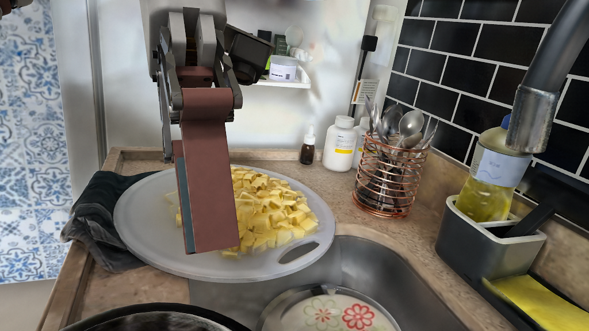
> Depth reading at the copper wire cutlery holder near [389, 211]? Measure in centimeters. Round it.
About 61 cm
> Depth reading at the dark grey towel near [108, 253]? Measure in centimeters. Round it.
About 41 cm
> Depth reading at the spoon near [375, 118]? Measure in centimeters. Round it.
About 61 cm
